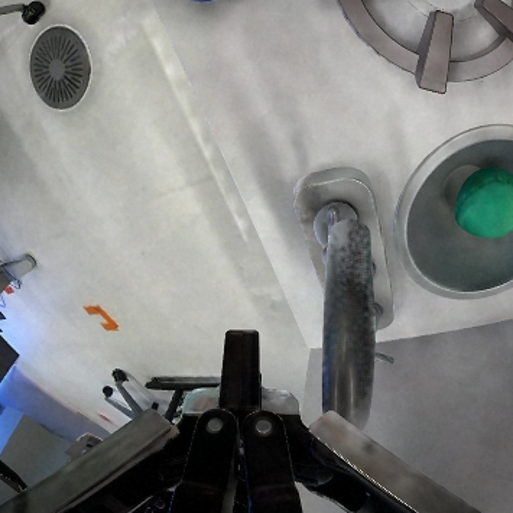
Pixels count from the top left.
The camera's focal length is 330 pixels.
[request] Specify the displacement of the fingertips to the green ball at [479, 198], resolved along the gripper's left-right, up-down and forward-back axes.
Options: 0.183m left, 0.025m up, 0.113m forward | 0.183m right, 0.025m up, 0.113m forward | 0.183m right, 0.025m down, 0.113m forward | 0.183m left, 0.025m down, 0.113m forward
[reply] 0.183m right, 0.025m up, 0.113m forward
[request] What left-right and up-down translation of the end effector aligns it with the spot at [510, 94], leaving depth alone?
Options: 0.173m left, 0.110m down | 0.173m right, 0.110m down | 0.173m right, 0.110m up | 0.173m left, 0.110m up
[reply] 0.173m right, 0.110m up
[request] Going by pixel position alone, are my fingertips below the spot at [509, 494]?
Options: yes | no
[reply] no
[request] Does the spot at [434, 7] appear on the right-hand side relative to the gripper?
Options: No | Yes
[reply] Yes
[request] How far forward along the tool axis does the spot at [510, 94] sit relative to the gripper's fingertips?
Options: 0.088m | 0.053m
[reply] 0.088m
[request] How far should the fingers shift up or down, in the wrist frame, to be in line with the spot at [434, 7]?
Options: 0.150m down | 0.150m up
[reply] 0.150m up
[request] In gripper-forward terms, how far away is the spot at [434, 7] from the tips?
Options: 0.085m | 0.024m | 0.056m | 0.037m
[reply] 0.085m
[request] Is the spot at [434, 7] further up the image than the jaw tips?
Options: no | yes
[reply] yes
